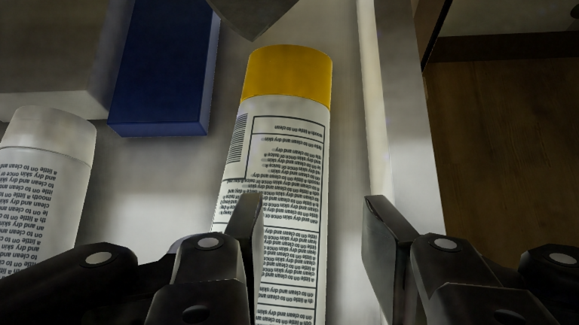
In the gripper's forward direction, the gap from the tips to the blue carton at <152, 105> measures 3.1 inches.
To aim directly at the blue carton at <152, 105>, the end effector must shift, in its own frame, up.
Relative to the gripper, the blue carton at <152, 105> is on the left.
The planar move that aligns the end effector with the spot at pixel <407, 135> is 1.4 inches right and 1.0 inches up.
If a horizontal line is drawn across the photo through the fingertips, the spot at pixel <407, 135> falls above it.
